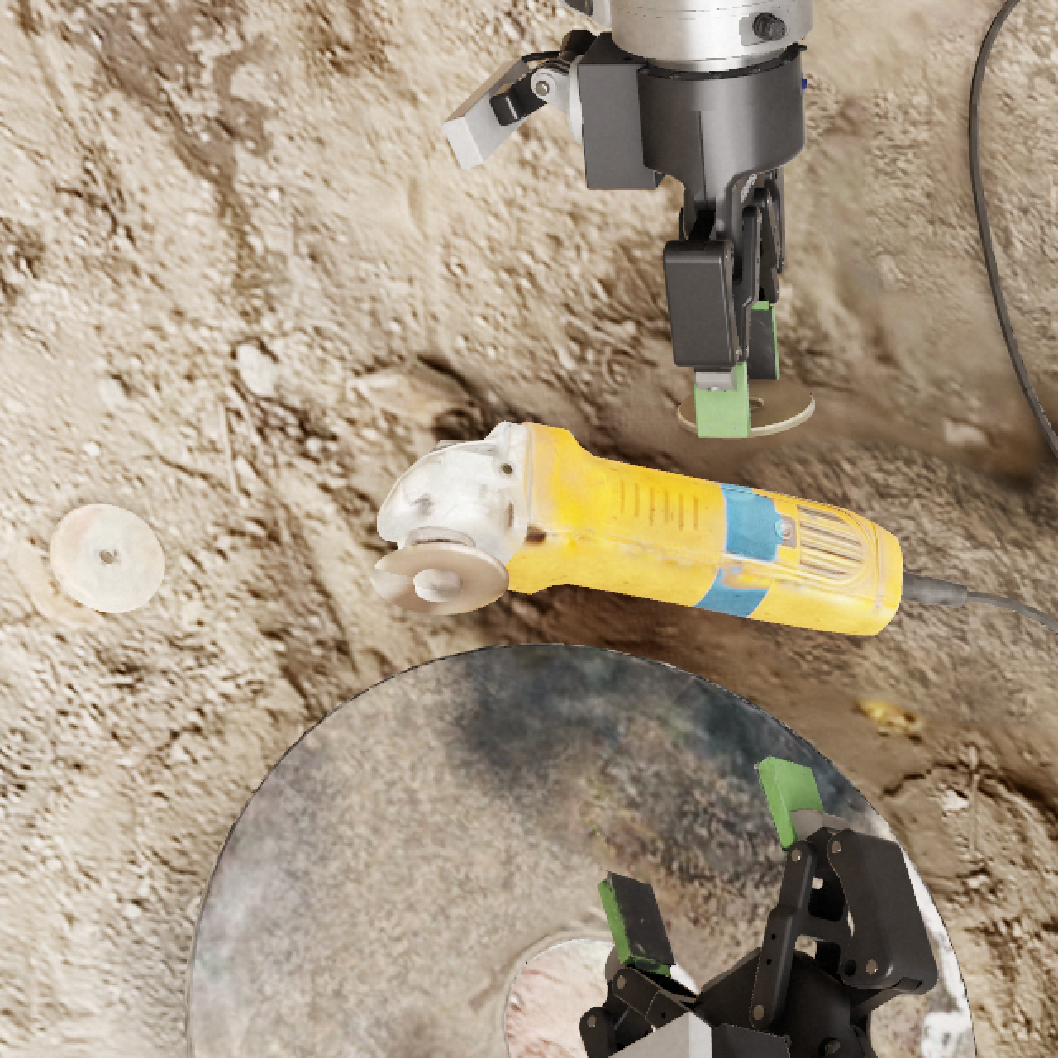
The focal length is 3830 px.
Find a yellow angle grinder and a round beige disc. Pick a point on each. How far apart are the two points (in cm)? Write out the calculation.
Yellow angle grinder: pixel (457, 505), depth: about 183.4 cm
Round beige disc: pixel (146, 561), depth: about 182.7 cm
Difference in the image plane: about 15.1 cm
Depth difference = 183.4 - 182.7 = 0.7 cm
Total distance = sqrt(difference in the image plane^2 + depth difference^2) = sqrt(15.1^2 + 0.7^2) = 15.1 cm
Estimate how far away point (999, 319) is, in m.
2.080
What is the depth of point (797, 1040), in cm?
134.2
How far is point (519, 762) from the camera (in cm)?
174.6
